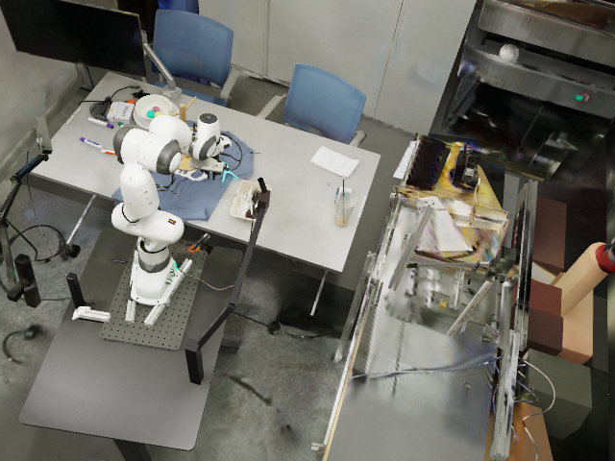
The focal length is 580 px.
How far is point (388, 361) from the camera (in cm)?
235.2
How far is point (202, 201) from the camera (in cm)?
267.8
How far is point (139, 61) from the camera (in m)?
2.796
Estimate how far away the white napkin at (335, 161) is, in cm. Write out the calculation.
Actual size ≈ 21.2 cm
Opposite edges: (316, 153), (353, 170)
Size in pixels = √((353 - 316)² + (170 - 153)²) = 41 px
Distance from the camera = focal length × actual size / size in pixels = 580 × 21.2 / 41 = 299.9 cm
